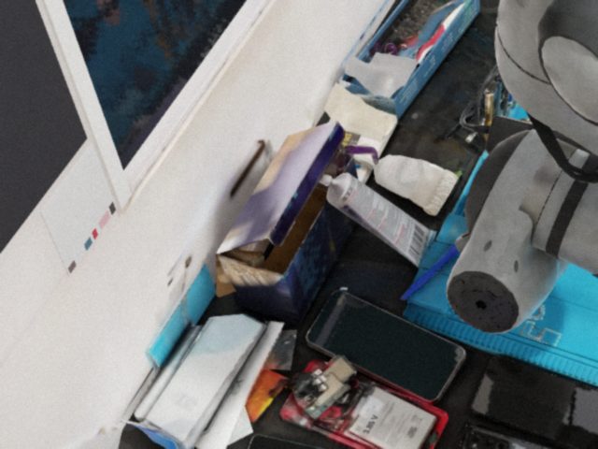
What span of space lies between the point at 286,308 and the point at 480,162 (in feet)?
0.980

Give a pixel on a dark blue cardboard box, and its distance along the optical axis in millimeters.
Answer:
(277, 299), 1445 millimeters

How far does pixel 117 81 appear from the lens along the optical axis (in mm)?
1215

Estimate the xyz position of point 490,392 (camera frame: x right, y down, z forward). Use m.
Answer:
(0.194, 0.170, 1.378)

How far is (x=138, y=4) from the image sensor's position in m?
1.211

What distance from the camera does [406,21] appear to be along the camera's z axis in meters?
1.712

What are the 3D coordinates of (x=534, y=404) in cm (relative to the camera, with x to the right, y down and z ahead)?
(23.7, 18.1, 136.2)

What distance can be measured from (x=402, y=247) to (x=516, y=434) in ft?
0.807

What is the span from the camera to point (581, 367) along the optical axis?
1.384 m

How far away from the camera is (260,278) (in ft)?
4.672

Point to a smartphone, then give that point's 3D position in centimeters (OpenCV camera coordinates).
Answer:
(376, 349), at (8.1, 13.1, 142.5)

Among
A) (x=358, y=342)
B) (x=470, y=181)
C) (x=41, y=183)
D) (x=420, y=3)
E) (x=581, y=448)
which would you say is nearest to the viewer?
(x=41, y=183)

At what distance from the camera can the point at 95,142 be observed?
1.209 m

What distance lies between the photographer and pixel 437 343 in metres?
1.419

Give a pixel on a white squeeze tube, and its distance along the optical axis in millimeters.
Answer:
(410, 180), 1548 millimeters

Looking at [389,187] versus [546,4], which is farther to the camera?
[389,187]

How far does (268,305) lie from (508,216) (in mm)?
367

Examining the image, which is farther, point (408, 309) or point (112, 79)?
point (408, 309)

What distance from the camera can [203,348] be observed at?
143.2 centimetres

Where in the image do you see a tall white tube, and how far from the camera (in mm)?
[393,232], 1465 mm

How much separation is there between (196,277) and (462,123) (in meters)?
0.334

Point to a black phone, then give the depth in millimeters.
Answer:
[526,389], 1374 millimeters

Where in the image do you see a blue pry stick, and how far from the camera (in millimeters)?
(425, 280), 1461 millimeters
